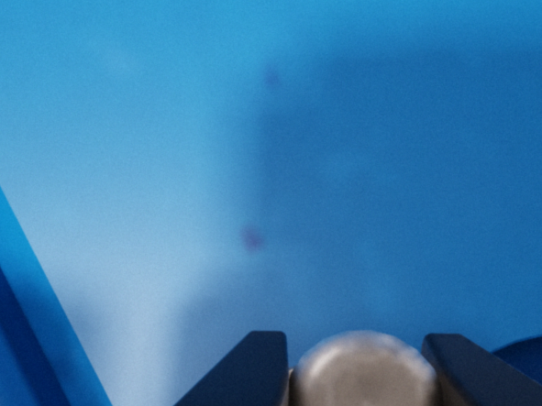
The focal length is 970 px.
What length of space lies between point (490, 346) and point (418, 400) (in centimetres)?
5.2

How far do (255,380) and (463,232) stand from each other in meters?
0.063

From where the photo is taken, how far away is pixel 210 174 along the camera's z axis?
0.475 feet

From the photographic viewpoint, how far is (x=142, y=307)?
14.3 cm

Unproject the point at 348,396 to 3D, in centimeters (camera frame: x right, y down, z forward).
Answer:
(0.8, 1.9, 9.4)

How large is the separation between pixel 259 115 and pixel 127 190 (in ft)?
0.075

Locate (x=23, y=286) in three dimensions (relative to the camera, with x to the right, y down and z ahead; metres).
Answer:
(-0.038, 0.013, 0.148)

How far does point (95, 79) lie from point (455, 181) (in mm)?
56

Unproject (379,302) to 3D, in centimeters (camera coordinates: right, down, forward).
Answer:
(1.6, 1.5, 14.3)

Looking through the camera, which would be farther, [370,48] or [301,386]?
[370,48]

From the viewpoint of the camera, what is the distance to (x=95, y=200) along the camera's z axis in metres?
0.144

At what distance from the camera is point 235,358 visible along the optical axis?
3.79 inches

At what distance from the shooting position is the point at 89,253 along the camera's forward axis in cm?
14.4

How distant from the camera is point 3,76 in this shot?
146mm

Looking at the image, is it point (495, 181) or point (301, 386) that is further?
point (495, 181)

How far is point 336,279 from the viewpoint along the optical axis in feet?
0.470

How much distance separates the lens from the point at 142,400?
0.141m

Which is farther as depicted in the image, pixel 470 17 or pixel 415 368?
pixel 470 17

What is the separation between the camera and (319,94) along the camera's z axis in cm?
14.6
